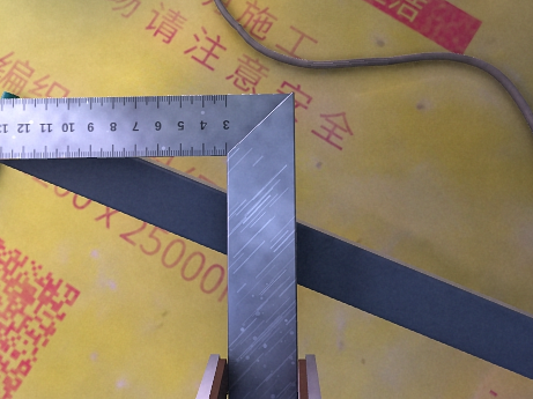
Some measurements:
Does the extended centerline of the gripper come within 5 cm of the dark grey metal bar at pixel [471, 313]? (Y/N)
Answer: N
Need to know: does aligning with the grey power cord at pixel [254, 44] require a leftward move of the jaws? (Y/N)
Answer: Y
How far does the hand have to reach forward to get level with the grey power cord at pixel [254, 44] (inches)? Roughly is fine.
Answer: 8
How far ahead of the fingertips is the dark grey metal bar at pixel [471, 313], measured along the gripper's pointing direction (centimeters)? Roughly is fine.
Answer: 3
